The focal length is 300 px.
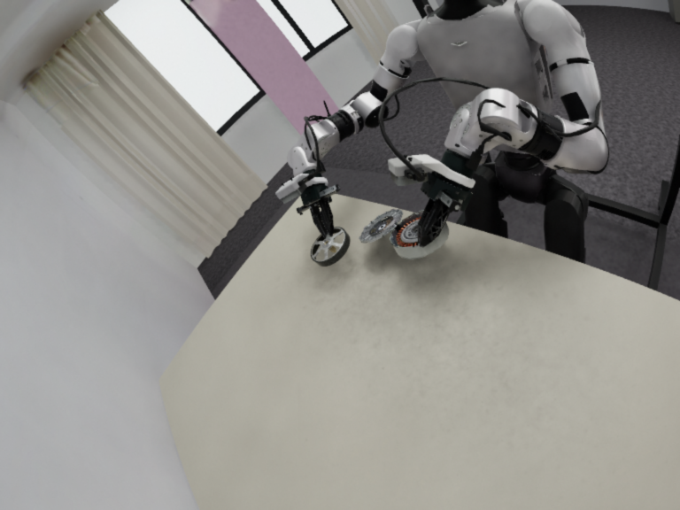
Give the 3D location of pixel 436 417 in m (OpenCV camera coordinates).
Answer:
(0.130, 0.218, 0.343)

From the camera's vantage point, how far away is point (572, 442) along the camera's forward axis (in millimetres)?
223

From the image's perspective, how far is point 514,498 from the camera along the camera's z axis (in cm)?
22.2

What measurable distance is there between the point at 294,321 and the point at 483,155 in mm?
467

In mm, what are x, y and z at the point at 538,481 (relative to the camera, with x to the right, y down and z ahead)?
(232, 264, 219)

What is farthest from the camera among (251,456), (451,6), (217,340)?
(217,340)

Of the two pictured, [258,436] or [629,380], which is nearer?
[629,380]

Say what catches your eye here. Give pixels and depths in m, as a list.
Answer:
- motor housing (400, 241): 0.467 m
- silver spoked rotor (328, 243): 0.569 m

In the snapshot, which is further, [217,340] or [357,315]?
[217,340]

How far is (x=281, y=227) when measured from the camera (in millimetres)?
855

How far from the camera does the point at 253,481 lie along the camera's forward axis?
1.351ft

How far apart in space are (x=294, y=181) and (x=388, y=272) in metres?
0.234

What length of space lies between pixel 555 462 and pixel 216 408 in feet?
2.108

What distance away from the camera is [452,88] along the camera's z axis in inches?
17.65

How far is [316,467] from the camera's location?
381 mm

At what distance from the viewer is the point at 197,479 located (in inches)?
18.43

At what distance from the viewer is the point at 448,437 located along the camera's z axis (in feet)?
1.041

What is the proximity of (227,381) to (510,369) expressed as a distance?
57.2cm
